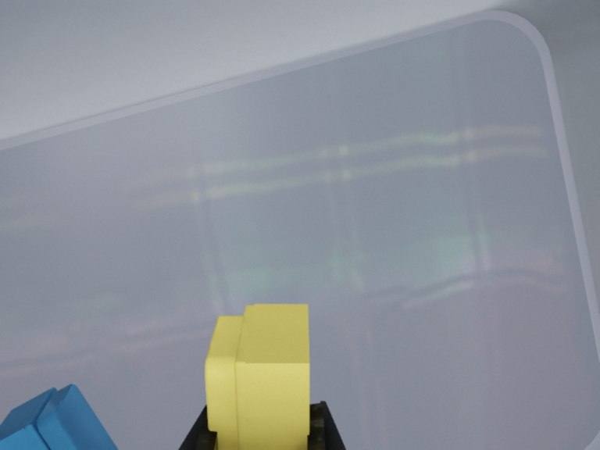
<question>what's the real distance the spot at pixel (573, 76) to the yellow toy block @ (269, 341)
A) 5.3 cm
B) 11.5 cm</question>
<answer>B</answer>
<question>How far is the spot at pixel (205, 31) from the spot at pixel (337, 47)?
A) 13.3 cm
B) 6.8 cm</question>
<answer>B</answer>
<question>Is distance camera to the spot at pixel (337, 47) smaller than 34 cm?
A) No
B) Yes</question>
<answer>B</answer>
